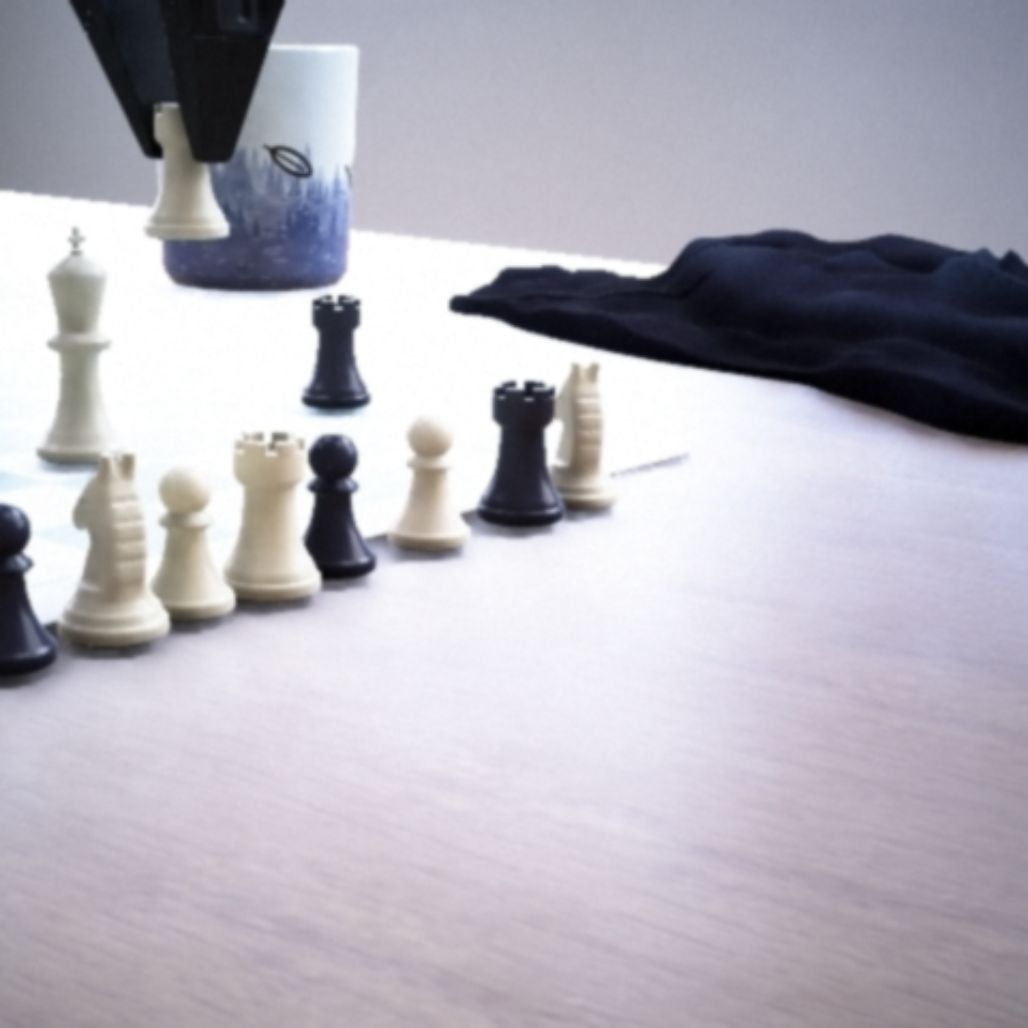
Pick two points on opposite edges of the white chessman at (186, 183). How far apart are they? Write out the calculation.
Physical span ≈ 2.8 cm
Endpoints: (186, 131), (186, 239)
Apparent span = 239 - 131 = 108 px
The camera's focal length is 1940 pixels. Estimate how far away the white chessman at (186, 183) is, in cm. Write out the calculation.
Depth = focal length · physical span / apparent span = 1940 · 2.8 / 108 = 50.3 cm
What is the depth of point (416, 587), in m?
0.445
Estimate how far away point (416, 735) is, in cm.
35.2
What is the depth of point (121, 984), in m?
0.259
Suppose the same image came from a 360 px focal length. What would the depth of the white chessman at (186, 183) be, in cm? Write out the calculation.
Depth = focal length · physical span / apparent span = 360 · 2.8 / 108 = 9.3 cm
